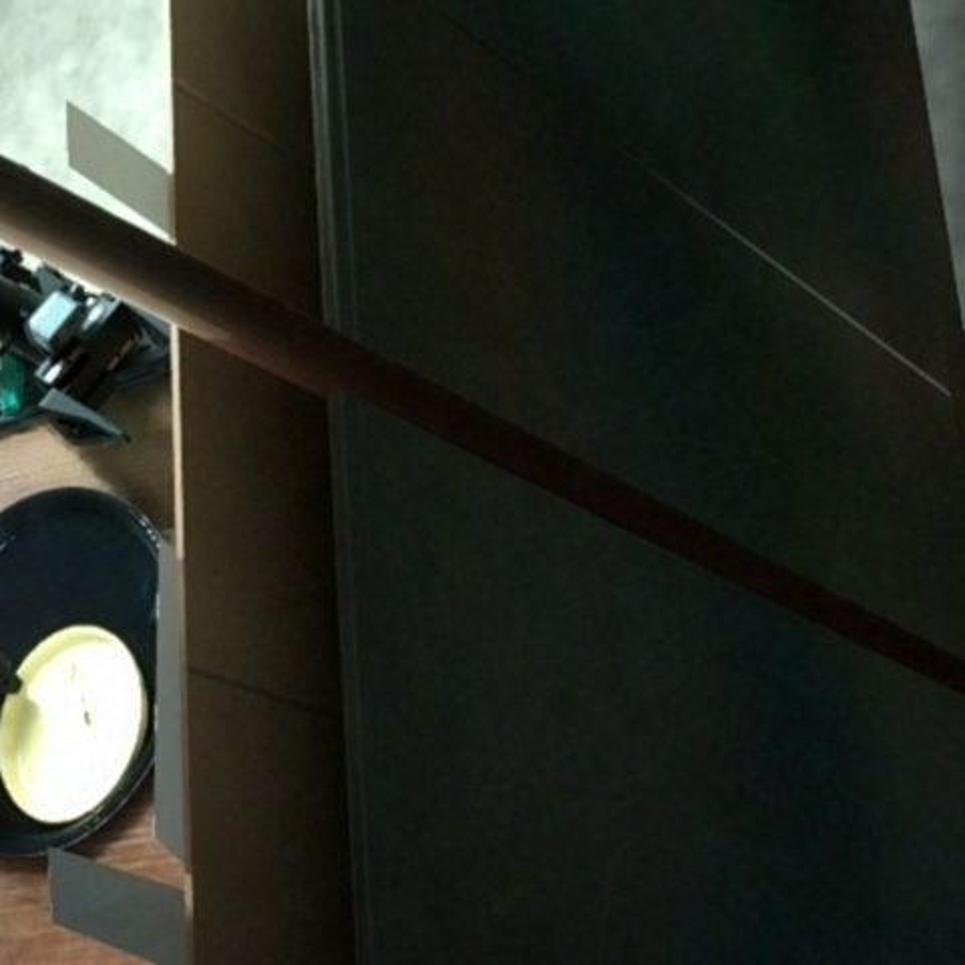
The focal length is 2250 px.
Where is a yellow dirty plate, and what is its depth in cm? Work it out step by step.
Location: (73, 740)
Opposite edges: (72, 627), (72, 818)
Size in pixels = 818 - 627 = 191 px
Physical size ≈ 18.2 cm
Distance = focal length * physical size / size in pixels = 2250 * 18.2 / 191 = 214.4 cm
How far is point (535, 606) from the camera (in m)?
1.56
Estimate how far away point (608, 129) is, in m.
1.86
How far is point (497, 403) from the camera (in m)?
1.59
